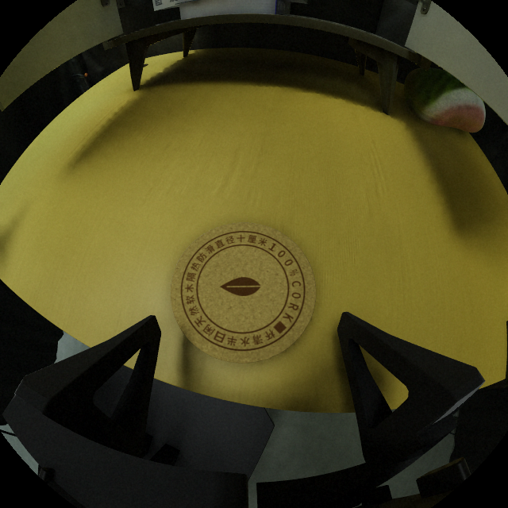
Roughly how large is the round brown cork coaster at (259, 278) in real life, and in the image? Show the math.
Physical size: about 9.8 cm
Opposite edges: (170, 292), (315, 292)
Apparent size = 315 - 170 = 145 px
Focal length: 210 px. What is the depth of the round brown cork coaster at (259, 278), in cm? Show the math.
Distance = focal length * physical size / apparent size = 210 * 9.8 / 145 = 14.2 cm
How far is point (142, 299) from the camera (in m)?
0.139
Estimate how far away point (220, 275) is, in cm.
14.1
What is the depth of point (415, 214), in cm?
17.7
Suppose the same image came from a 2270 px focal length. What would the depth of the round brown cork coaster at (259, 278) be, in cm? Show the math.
Distance = focal length * physical size / apparent size = 2270 * 9.8 / 145 = 153.4 cm
